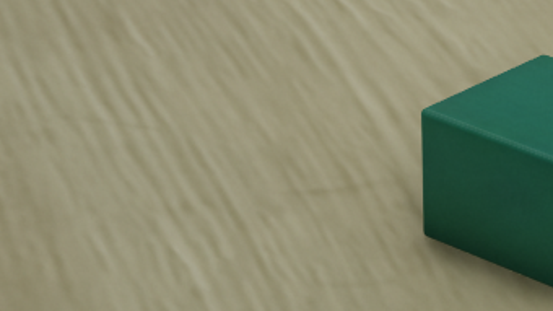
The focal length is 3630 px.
<question>Find the depth of point (104, 121). No need to be exact.</question>
<answer>approximately 68cm</answer>
<question>What's the depth of point (171, 64) in this frame? No need to be exact.</question>
<answer>approximately 71cm</answer>
<question>Ranking point (54, 277) and point (335, 18) by distance from the camera, which comes out farther?</question>
<answer>point (335, 18)</answer>
<question>Give the depth of point (137, 69) relative to the camera. No need to be exact.</question>
<answer>approximately 70cm</answer>
<question>Tell me how far it is between point (396, 18) and point (171, 64). No need to be exact.</question>
<answer>approximately 5cm</answer>
<question>depth of point (186, 155)
No need to be exact.</question>
<answer>approximately 67cm</answer>
<question>In this picture, how far from the camera is point (396, 18)? No need to be exact.</question>
<answer>approximately 72cm</answer>
